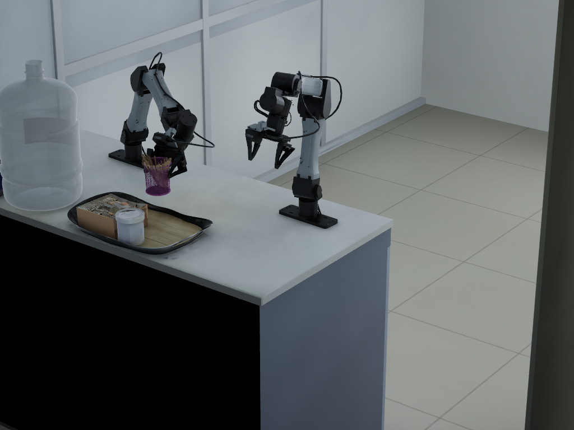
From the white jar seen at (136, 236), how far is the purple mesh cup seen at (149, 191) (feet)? 0.7
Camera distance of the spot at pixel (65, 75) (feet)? 19.2
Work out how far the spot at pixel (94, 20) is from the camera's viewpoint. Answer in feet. 19.4
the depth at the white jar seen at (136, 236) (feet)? 14.3
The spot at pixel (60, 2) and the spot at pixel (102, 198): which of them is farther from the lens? spot at pixel (60, 2)
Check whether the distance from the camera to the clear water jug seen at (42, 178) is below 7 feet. no
